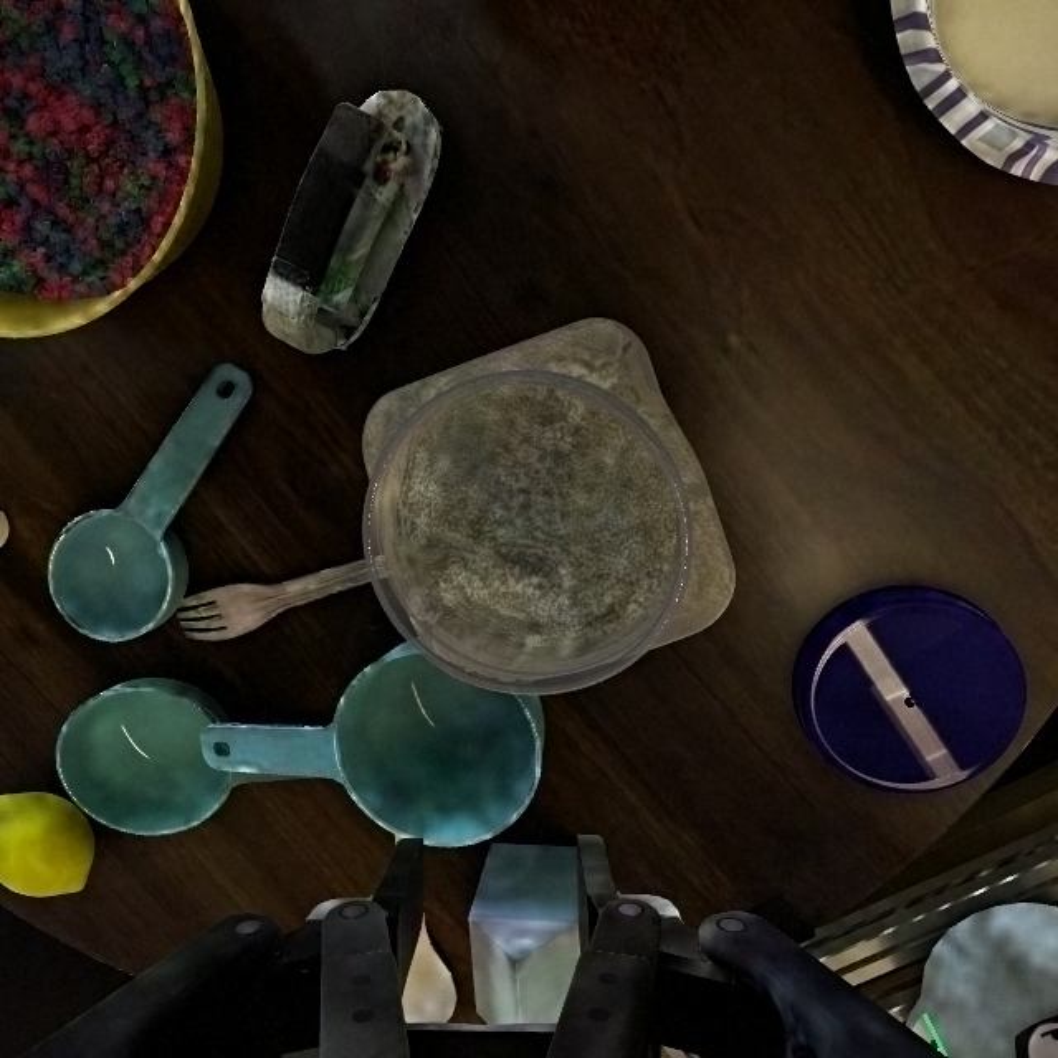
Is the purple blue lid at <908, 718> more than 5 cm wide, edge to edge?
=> yes
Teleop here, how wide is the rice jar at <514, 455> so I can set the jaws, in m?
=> I'd estimate 0.096 m.
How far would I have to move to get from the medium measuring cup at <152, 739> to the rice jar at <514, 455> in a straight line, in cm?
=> 29.3 cm or so.
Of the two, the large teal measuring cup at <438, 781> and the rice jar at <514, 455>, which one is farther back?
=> The large teal measuring cup is deeper.
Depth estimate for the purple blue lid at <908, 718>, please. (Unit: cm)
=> 32.9 cm.
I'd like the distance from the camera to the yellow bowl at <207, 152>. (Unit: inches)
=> Estimated at 11.3 in.
